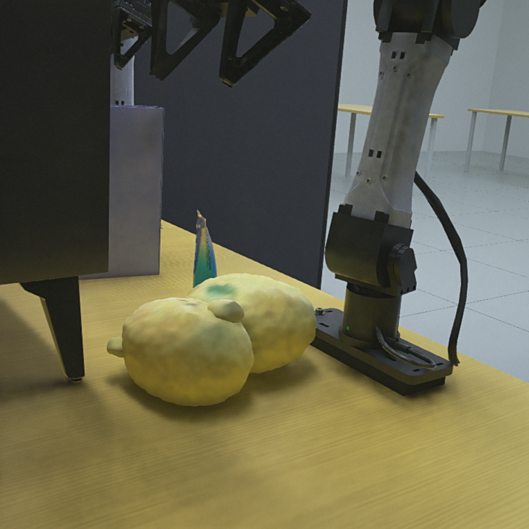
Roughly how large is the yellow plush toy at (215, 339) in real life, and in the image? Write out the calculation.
Actual span ≈ 20.4 cm
Edges: (128, 373), (312, 303)
Span in the image = √((312 - 128)² + (373 - 303)²) = 197 px
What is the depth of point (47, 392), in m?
0.681
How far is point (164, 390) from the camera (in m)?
0.664
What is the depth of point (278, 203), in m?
2.270
